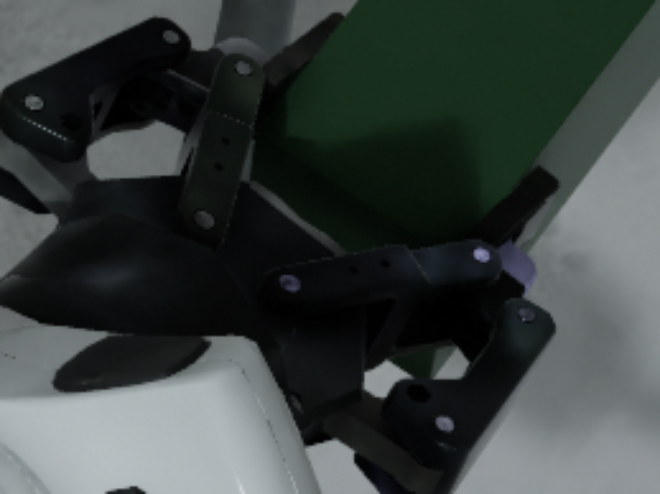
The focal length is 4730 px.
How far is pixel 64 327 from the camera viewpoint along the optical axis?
1.023 meters

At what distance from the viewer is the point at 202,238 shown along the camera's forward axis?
1102 millimetres

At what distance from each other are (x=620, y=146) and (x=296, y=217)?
52.2 centimetres

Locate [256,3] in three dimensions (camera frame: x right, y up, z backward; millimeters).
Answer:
(-24, 79, -1535)

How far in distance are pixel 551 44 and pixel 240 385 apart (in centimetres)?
21.8

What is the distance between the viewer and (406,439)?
3.590 feet

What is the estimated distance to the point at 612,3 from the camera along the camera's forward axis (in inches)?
46.47

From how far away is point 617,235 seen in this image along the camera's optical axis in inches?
64.32

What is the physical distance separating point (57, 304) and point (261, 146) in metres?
0.130

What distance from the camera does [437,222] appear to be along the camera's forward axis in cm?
115.3

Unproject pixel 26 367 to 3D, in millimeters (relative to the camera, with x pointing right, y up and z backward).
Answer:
(-65, -26, -1010)

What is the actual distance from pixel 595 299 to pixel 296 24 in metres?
0.141

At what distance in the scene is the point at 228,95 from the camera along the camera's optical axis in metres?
1.142

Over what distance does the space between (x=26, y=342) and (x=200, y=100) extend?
149mm

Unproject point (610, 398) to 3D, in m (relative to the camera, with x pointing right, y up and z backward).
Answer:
(0.096, -0.052, -1.628)

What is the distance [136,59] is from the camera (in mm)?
1140

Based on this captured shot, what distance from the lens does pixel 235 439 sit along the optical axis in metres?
0.985
